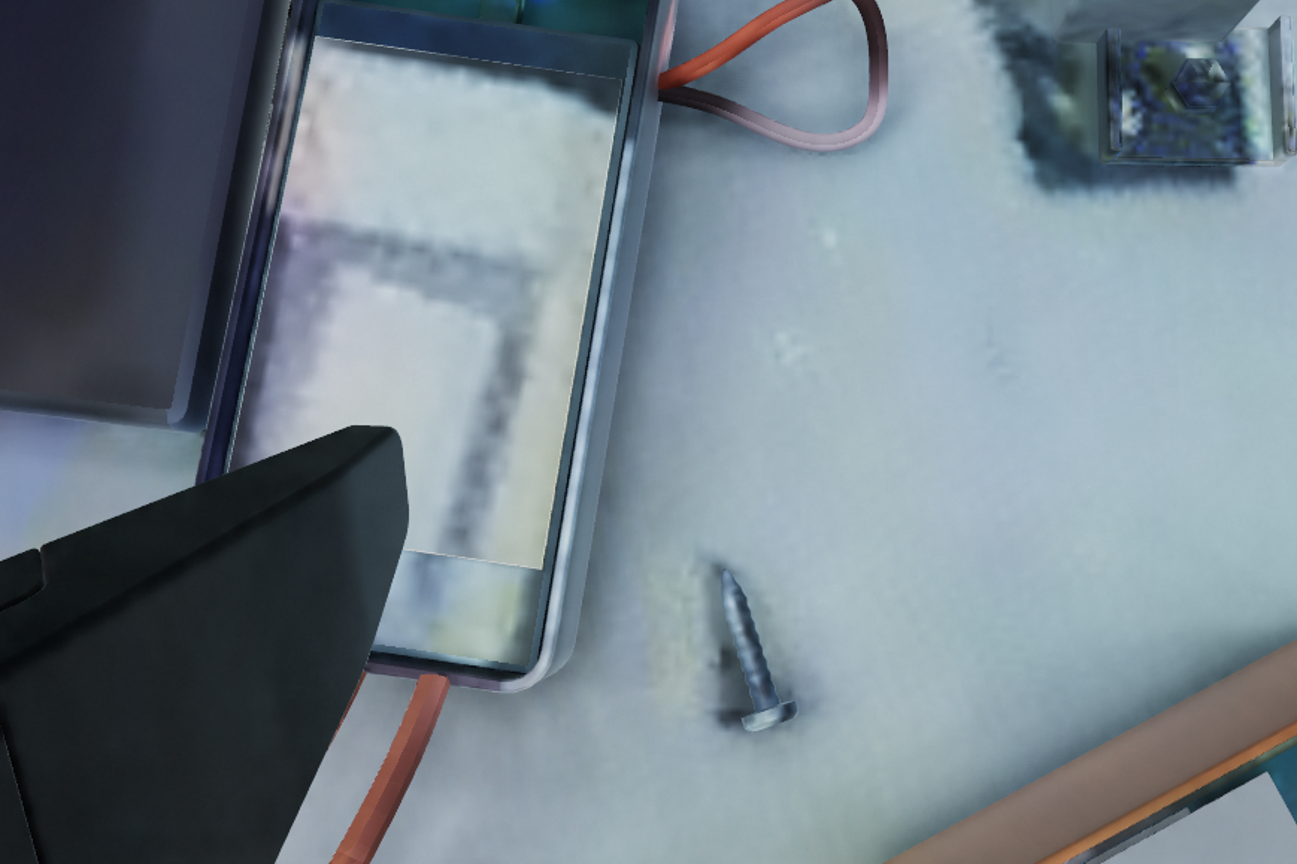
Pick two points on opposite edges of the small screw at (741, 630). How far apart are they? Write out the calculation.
Real size ≈ 3.1 cm
Opposite edges: (722, 570), (773, 725)
Size in the image = √((773 - 722)² + (725 - 570)²) = 163 px
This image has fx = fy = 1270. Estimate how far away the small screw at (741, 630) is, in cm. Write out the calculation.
Distance from the camera = focal length · real size / size in the image = 1270 · 3.1 / 163 = 24.2 cm
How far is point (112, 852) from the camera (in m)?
0.074
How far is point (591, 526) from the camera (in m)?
0.246
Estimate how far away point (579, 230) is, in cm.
23.2
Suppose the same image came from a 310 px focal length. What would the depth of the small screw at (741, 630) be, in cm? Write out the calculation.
Distance from the camera = focal length · real size / size in the image = 310 · 3.1 / 163 = 5.9 cm
